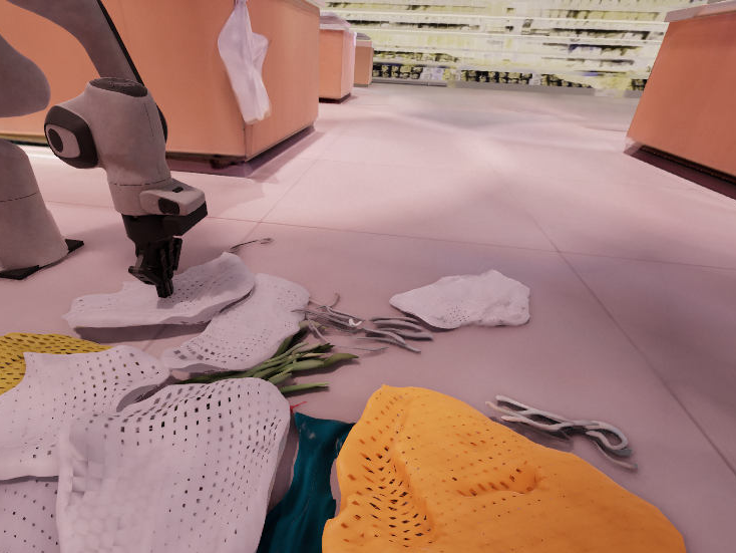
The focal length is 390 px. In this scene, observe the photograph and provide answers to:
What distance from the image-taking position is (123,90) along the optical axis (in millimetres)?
480

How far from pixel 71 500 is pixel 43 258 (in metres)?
0.630

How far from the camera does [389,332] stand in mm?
648

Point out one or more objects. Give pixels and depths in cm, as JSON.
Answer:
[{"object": "white foam fruit net", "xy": [138, 314], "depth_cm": 58.3}, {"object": "green leaf stems", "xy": [274, 365], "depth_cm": 55.4}]

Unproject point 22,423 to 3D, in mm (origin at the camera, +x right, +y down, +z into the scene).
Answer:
(-404, 171, 421)

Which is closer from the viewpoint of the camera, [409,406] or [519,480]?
[519,480]

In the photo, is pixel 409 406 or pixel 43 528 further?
pixel 409 406

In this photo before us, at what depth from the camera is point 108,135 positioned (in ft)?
1.608

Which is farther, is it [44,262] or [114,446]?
[44,262]

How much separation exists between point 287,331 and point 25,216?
592 millimetres

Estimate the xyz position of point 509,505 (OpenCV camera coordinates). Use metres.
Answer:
(0.135, 0.222, 0.387)

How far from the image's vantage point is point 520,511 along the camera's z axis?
0.384m

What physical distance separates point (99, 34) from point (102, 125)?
0.599ft

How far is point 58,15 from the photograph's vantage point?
1.687 ft

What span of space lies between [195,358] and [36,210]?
0.539 m

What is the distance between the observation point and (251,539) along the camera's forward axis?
1.105 feet

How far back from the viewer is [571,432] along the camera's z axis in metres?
0.516

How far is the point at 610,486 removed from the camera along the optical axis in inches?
16.72
